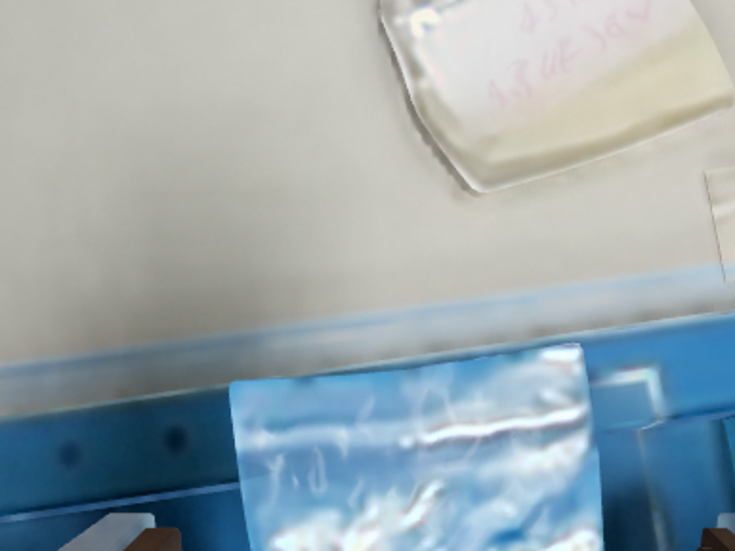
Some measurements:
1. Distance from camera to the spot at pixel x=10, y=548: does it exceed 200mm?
no
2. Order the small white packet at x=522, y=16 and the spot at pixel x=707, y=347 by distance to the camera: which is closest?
It's the spot at pixel x=707, y=347.
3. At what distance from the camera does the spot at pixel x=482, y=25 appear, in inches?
The camera is 3.6in from the spot at pixel x=482, y=25.
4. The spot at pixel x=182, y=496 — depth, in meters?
0.080m, roughly.
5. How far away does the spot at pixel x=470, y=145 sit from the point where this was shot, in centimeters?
The depth is 9.0cm.
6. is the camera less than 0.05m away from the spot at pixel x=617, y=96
no
